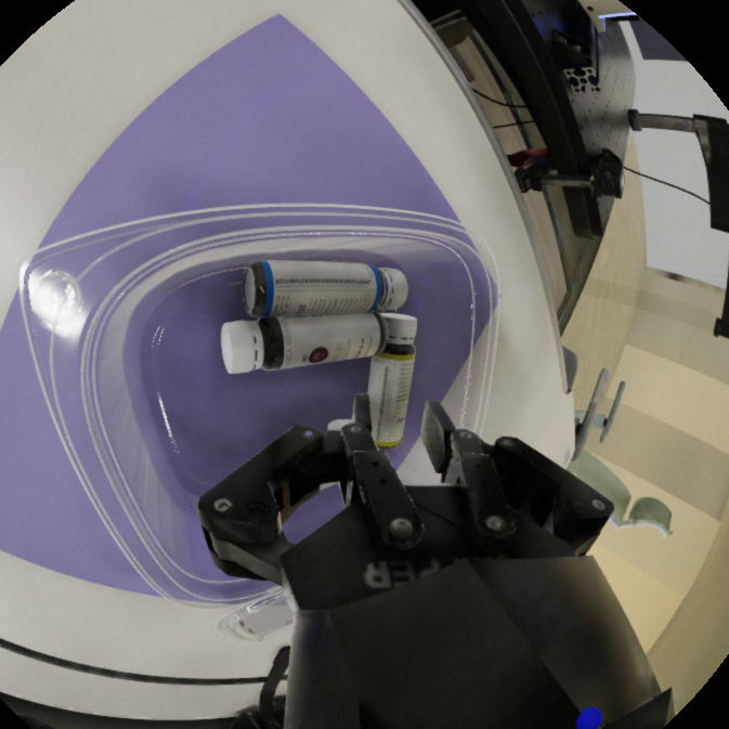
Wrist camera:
How far would I have to move to get from the chair at <613, 489> to the white-labeled bottle at <369, 327> in a straight line?
roughly 1.551 m
Work out which of the white-labeled bottle at <369, 327> and the chair at <613, 489> is closer to the camera.
the white-labeled bottle
Range to the surface at <427, 109>?
roughly 0.164 m
How far is the surface at <568, 166> from me, looking through this camera?
roughly 0.247 m
Judging from the image, how far is the surface at <535, 552> from the surface at <361, 301>?
roughly 0.120 m
